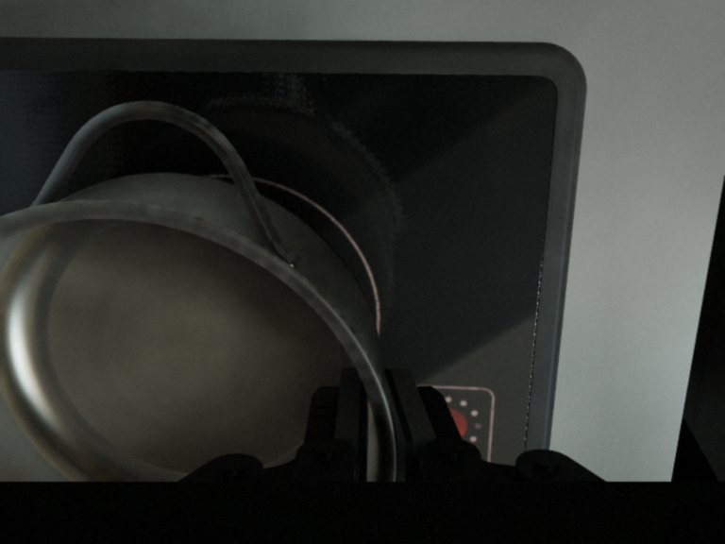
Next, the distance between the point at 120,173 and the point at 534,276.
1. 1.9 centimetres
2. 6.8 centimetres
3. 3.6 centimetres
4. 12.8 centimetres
4
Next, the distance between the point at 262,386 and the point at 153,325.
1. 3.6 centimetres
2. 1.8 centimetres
1
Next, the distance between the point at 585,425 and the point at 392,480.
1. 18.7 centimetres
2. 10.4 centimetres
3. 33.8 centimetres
2
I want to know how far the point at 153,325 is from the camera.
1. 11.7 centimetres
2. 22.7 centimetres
2
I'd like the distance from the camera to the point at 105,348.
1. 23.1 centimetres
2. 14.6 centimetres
1
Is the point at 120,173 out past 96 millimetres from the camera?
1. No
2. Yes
2
